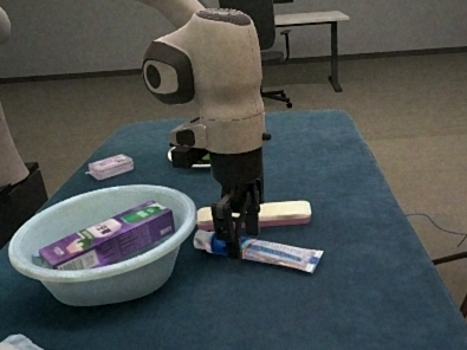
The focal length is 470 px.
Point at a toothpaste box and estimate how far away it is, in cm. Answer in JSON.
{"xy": [159, 218], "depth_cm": 70.5}
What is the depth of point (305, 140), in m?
1.197
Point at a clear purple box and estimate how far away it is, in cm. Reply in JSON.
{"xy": [120, 164], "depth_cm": 106.3}
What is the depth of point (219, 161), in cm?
63.3
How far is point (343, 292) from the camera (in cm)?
62.9
